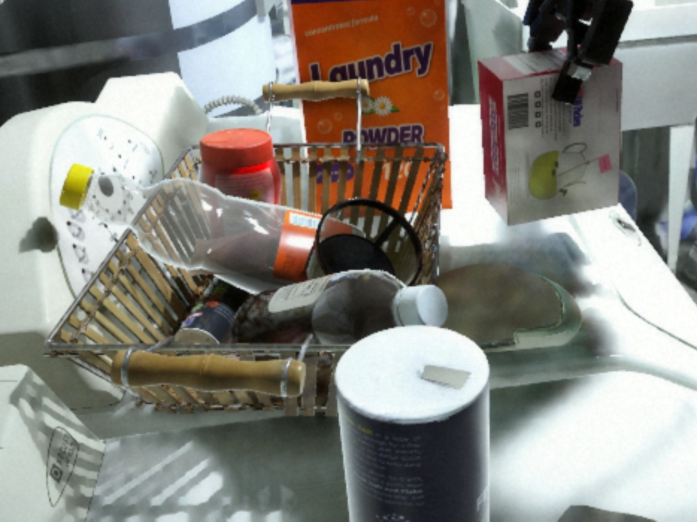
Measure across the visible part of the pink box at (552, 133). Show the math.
Real span ≈ 15.8 cm
Edge pixels: (548, 49), (557, 215)
Span in pixels = sqrt((557 - 548)^2 + (215 - 49)^2) = 166 px
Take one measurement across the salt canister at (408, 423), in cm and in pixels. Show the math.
Real span ≈ 8.2 cm
Edge pixels: (340, 423), (489, 423)
Span in pixels = 489 - 340 = 149 px
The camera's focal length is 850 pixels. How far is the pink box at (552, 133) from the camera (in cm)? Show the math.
Depth = focal length * real span / span in pixels = 850 * 15.8 / 166 = 80.9 cm
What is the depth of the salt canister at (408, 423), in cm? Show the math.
Depth = focal length * real span / span in pixels = 850 * 8.2 / 149 = 46.8 cm
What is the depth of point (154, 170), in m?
0.937
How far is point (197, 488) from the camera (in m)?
0.577
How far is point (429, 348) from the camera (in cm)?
48.5
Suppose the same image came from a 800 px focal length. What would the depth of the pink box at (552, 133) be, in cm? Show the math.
Depth = focal length * real span / span in pixels = 800 * 15.8 / 166 = 76.1 cm
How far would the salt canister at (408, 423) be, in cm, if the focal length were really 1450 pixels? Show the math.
Depth = focal length * real span / span in pixels = 1450 * 8.2 / 149 = 79.8 cm
